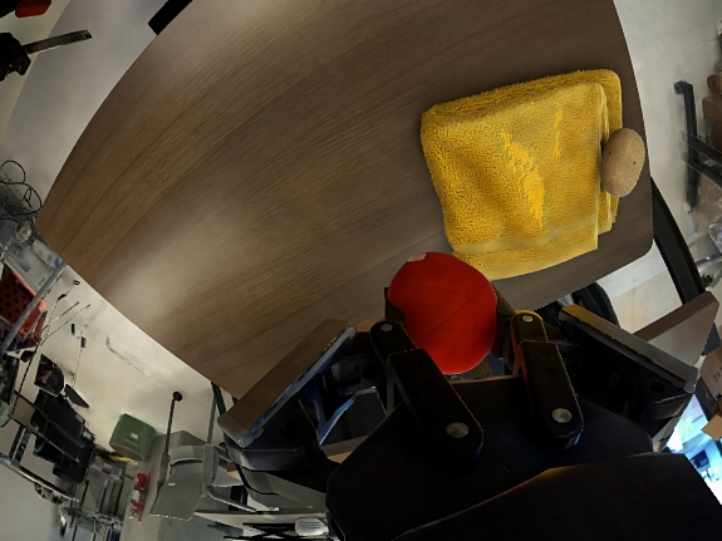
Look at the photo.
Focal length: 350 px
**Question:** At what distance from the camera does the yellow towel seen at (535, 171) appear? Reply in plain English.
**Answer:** The yellow towel seen at (535, 171) sits about 25.3 cm away.

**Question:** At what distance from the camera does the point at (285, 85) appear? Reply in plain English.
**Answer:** The point at (285, 85) sits about 23.3 cm away.

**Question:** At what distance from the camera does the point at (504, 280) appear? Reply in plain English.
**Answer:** The point at (504, 280) sits about 35.3 cm away.

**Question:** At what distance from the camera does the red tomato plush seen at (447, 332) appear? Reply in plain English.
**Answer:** The red tomato plush seen at (447, 332) sits about 12.7 cm away.

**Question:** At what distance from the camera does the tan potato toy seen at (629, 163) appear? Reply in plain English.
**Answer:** The tan potato toy seen at (629, 163) sits about 20.8 cm away.

